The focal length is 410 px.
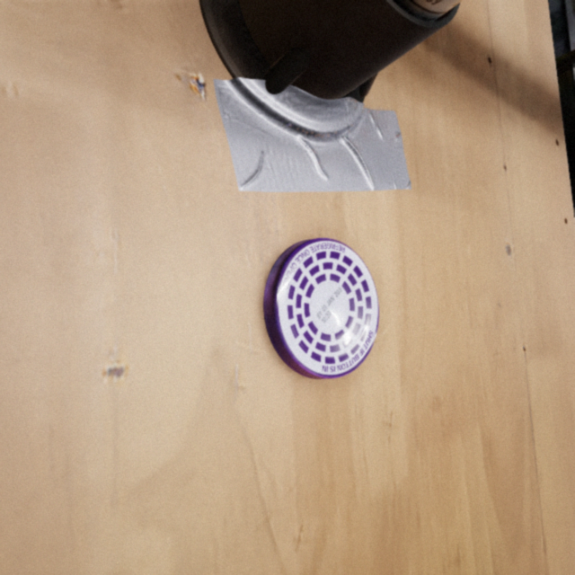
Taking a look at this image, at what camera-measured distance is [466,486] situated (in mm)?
252

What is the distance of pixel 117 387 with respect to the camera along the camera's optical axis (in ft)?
0.453

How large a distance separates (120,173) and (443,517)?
9.68 inches

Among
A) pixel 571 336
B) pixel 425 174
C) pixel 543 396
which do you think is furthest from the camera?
pixel 571 336

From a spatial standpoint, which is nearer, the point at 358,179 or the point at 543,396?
the point at 358,179

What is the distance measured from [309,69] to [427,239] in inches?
5.05

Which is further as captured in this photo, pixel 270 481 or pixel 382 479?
pixel 382 479

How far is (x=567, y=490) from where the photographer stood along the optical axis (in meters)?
0.335

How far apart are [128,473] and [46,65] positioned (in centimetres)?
14.0

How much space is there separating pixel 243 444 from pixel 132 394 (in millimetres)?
50

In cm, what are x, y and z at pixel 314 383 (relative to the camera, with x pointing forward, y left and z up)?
(18.9, -1.3, -4.5)

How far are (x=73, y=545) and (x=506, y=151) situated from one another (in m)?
0.378

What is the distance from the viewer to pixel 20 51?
0.433 feet

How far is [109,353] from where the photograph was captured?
13.8 centimetres

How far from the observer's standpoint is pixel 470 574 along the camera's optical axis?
9.61 inches

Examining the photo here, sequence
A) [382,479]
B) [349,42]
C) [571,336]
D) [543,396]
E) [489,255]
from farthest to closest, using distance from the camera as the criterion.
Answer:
1. [571,336]
2. [543,396]
3. [489,255]
4. [382,479]
5. [349,42]

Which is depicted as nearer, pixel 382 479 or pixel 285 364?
pixel 285 364

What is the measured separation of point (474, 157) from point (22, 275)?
300 millimetres

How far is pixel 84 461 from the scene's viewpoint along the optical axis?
0.130 meters

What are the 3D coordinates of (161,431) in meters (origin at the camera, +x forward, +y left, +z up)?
(0.145, 0.045, -0.051)

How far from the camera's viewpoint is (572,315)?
1.257 ft

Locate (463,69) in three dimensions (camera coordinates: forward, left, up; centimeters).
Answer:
(30.9, -13.3, 16.5)

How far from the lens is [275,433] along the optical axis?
0.174 meters
